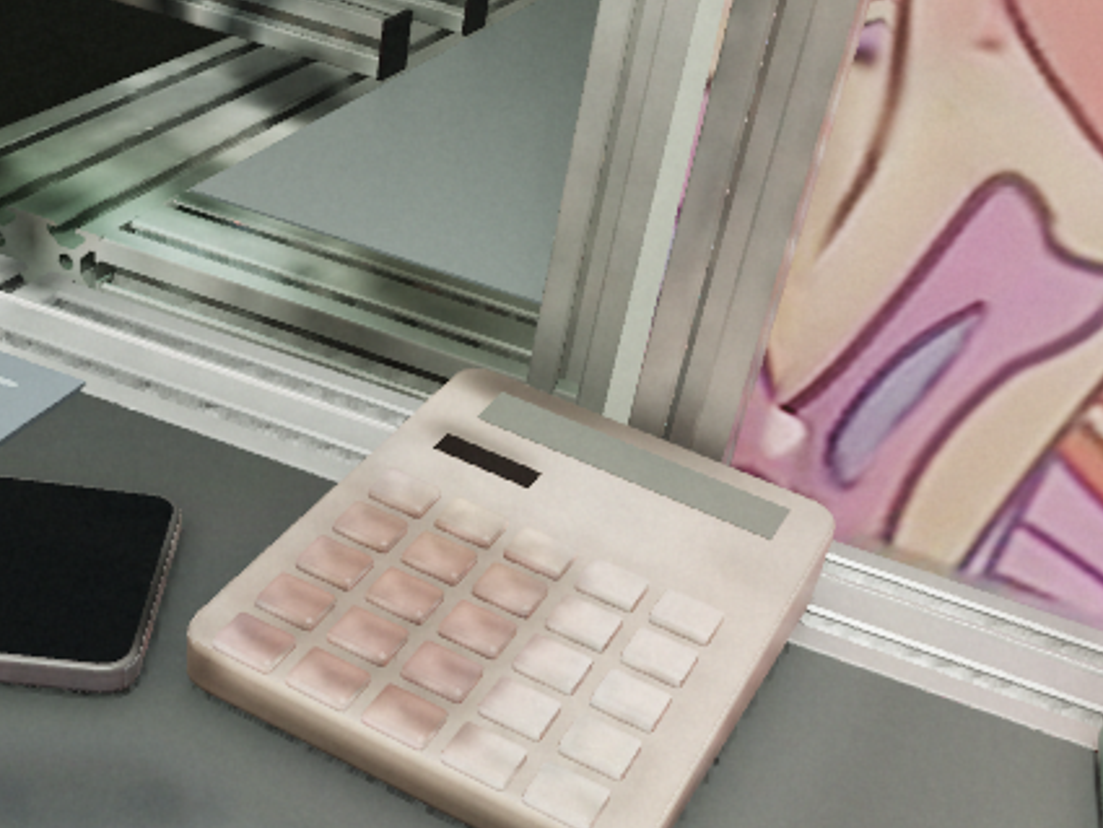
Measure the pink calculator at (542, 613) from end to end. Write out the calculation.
Actual size ≈ 12.1 cm
Opposite edges: (321, 500), (741, 715)
Size in the image = √((741 − 321)² + (715 − 500)²) = 472 px
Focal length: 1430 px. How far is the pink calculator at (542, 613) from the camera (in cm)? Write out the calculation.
Distance from the camera = focal length × actual size ÷ size in the image = 1430 × 12.1 ÷ 472 = 36.7 cm
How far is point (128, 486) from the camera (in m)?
0.402
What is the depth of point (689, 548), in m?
0.374
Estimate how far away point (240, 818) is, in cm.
30.9
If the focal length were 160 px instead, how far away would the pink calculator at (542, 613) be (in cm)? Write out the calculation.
Distance from the camera = focal length × actual size ÷ size in the image = 160 × 12.1 ÷ 472 = 4.1 cm
